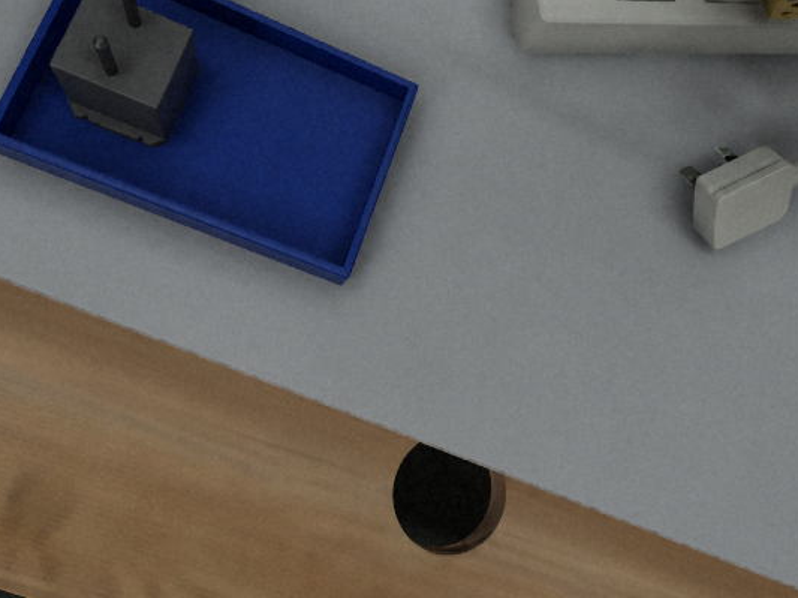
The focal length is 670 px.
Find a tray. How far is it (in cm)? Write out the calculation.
Location: (294, 125)
Opposite edges: (161, 216), (242, 6)
Apparent size = sqrt((242 - 161)**2 + (216 - 6)**2) = 225 px
Physical size ~ 8.6 cm
Depth = focal length * physical size / apparent size = 670 * 8.6 / 225 = 25.6 cm
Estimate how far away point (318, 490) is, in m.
0.27
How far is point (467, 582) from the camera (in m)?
0.27
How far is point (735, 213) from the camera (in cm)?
27.8
